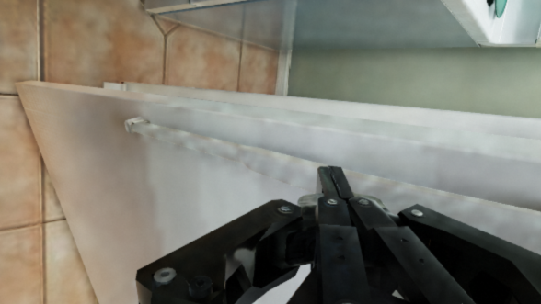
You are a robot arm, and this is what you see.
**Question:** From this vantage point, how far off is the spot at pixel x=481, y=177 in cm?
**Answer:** About 21.1 centimeters

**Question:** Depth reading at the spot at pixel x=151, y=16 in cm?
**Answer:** About 108.0 centimeters

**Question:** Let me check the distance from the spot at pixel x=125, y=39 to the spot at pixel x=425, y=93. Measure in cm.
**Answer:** About 100.6 centimeters

